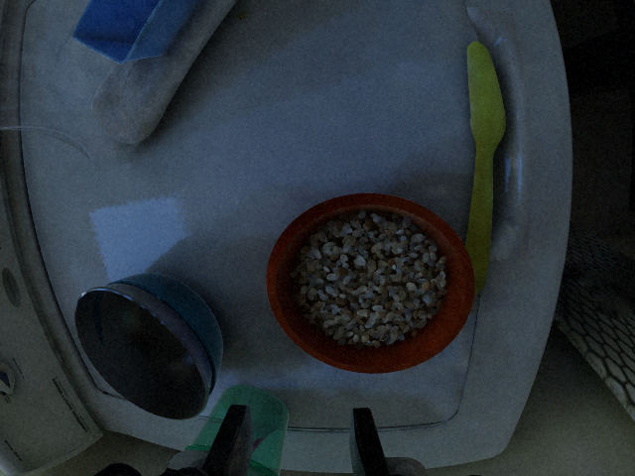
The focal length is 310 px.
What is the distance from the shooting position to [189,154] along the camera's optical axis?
0.619ft

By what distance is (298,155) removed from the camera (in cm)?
18.2

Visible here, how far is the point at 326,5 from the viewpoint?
6.05 inches

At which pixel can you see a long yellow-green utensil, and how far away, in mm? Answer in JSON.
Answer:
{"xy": [480, 217], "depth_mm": 180}

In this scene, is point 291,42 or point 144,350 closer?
point 291,42

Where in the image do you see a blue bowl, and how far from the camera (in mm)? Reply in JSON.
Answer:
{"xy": [190, 311], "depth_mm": 183}

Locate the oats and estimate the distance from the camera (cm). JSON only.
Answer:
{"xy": [340, 288], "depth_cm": 17.5}

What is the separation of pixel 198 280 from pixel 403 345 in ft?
0.50

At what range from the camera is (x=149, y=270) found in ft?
0.72

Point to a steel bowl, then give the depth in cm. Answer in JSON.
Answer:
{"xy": [165, 368], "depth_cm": 22.7}

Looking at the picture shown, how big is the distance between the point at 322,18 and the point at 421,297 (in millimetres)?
185

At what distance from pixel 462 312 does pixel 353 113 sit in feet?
0.44

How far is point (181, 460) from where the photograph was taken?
70 millimetres

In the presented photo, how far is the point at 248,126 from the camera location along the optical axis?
180mm

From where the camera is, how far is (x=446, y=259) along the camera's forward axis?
0.547 ft

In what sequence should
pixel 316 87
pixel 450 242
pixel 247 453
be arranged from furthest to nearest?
pixel 316 87 → pixel 450 242 → pixel 247 453

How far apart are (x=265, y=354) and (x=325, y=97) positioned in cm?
19.2

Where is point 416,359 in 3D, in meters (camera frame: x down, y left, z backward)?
(0.075, -0.061, -0.173)

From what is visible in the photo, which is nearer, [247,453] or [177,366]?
[247,453]

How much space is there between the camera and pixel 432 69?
0.16m

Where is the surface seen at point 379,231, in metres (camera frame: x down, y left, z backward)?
(-0.004, -0.034, -0.167)
